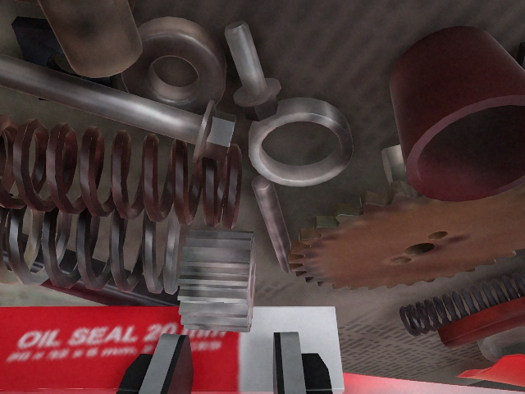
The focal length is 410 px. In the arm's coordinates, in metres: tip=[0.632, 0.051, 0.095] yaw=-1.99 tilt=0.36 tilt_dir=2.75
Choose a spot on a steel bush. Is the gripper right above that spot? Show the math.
Steel bush: at (296, 111)
Where the gripper would land: (233, 261)
Gap right in the picture ≈ 0.017 m
Gap up in the picture ≈ 0.066 m
Picture right, in the arm's axes = (cos(yaw), sin(yaw)) = (cos(-1.99), sin(-1.99)) = (-0.407, -0.913)
Picture up, in the arm's axes = (-sin(yaw), cos(yaw)) = (0.913, -0.407)
Move = gap right × picture right + gap up × picture up = 0.017 × (-0.407, -0.913) + 0.066 × (0.913, -0.407) = (0.053, -0.042) m
New position = tip + move = (0.632, 0.051) + (0.053, -0.042) = (0.685, 0.009) m
Length of the move = √(0.053² + (-0.042)²) = 0.068 m
Lined up (within 0.02 m)? 0.068 ≥ 0.02, so no
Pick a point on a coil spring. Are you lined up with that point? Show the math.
Coil spring: at (118, 223)
Where the gripper would land: (233, 261)
Gap right in the picture ≈ -0.023 m
Gap up in the picture ≈ 0.040 m
Picture right, in the arm's axes = (cos(yaw), sin(yaw)) = (cos(-1.99), sin(-1.99)) = (-0.407, -0.913)
Picture up, in the arm's axes = (-sin(yaw), cos(yaw)) = (0.913, -0.407)
Move = gap right × picture right + gap up × picture up = -0.023 × (-0.407, -0.913) + 0.040 × (0.913, -0.407) = (0.046, 0.005) m
New position = tip + move = (0.632, 0.051) + (0.046, 0.005) = (0.678, 0.056) m
Length of the move = √(0.046² + 0.005²) = 0.046 m
Lined up (within 0.02 m)? 0.046 ≥ 0.02, so no
